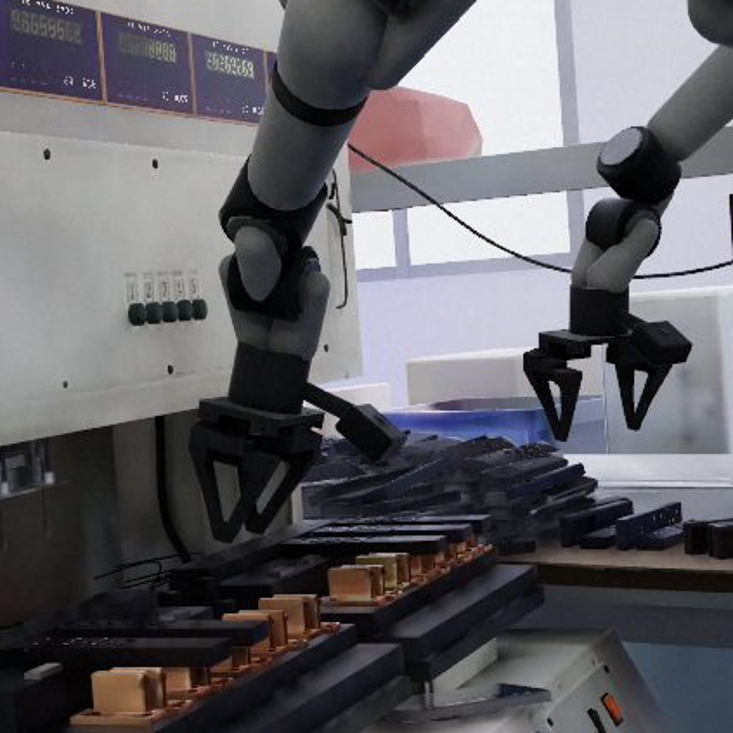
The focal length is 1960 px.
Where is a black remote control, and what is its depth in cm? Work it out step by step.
Pixel: (357, 546)
Opposite edges: (279, 548), (446, 545)
Apparent size = sqrt((446 - 279)^2 + (548 - 545)^2) = 167 px
Physical size ≈ 15.5 cm
Distance from the camera = focal length * physical size / apparent size = 1960 * 15.5 / 167 = 181.9 cm
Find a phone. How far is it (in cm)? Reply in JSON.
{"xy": [435, 702], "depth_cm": 160.1}
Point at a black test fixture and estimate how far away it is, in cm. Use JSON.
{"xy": [283, 713], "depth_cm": 131.5}
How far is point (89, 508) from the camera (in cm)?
209.9
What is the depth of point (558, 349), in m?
1.879
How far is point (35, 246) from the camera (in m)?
1.414
